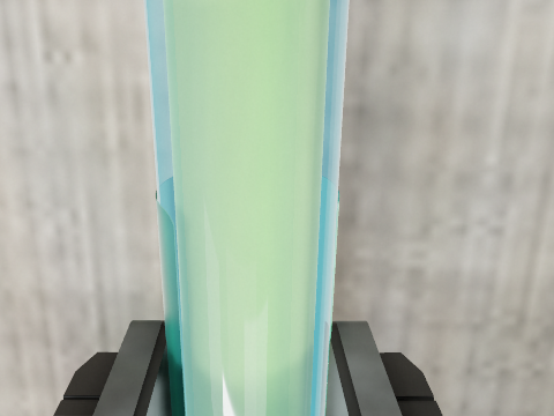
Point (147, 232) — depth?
About 5.0 inches
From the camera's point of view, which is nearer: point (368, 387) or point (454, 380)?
Point (368, 387)
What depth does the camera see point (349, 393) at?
About 2.9 inches
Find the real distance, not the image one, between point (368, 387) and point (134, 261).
About 2.8 inches
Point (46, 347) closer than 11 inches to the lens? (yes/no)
Yes
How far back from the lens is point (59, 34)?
About 4.4 inches
